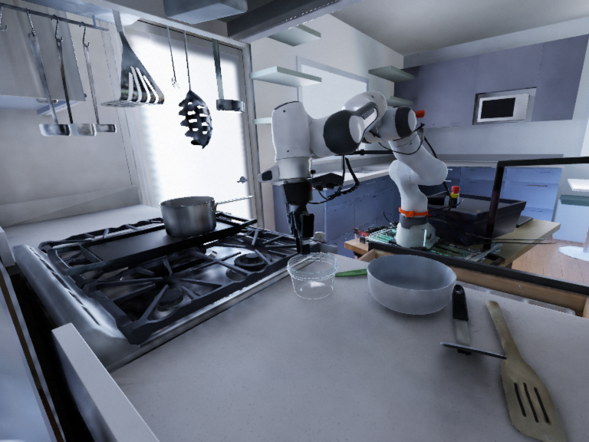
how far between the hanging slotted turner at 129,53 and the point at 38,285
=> 530 mm
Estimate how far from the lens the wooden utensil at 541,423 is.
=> 317 mm
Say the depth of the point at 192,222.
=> 875 mm
